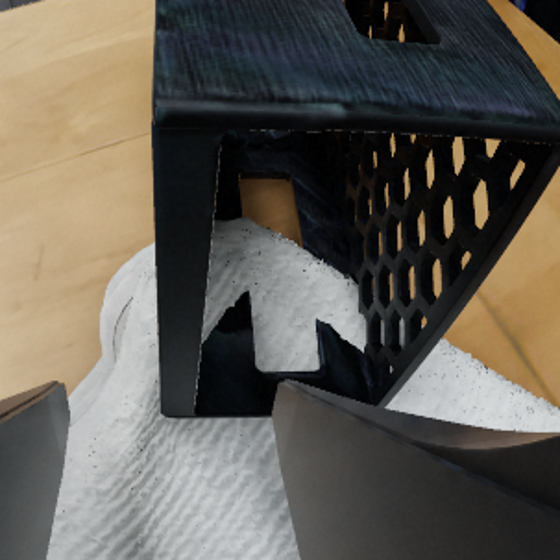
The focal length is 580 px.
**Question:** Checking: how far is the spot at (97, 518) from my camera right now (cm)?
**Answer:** 16.5 cm

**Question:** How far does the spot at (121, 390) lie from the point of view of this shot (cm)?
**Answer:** 18.3 cm

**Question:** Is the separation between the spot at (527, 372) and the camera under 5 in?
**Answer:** nope

